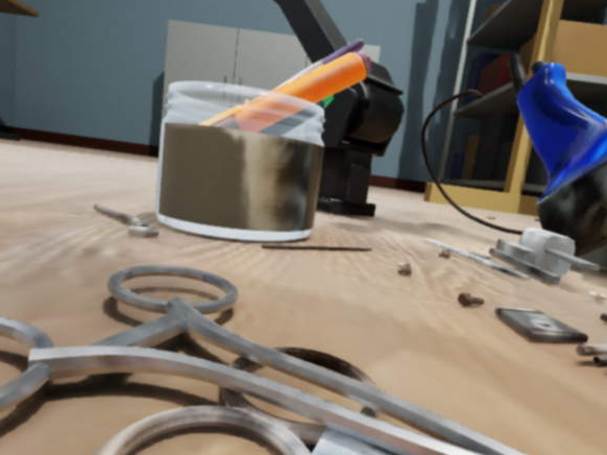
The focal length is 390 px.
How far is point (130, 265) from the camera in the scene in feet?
0.470

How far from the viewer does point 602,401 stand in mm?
86

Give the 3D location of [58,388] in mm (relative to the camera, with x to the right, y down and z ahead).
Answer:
(-42, 27, 67)

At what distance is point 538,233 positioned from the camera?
243 mm

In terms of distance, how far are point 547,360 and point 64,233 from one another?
0.194 meters

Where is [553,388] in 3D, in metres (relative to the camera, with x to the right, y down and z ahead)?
(0.058, 0.037, 0.089)

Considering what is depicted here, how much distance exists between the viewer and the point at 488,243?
1.145 ft

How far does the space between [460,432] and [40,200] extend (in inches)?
11.38

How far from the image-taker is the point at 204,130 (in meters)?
0.202

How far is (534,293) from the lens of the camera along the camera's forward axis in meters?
0.180

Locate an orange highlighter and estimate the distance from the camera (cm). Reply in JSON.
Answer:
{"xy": [314, 88], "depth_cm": 21.8}

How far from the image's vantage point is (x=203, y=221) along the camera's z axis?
208mm

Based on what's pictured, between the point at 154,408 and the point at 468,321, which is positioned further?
the point at 468,321

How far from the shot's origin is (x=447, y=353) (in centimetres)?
10.1

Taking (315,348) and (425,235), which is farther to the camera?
(425,235)

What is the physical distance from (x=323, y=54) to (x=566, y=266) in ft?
1.094

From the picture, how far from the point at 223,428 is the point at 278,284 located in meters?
0.082

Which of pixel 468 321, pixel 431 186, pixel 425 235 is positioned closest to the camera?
pixel 468 321
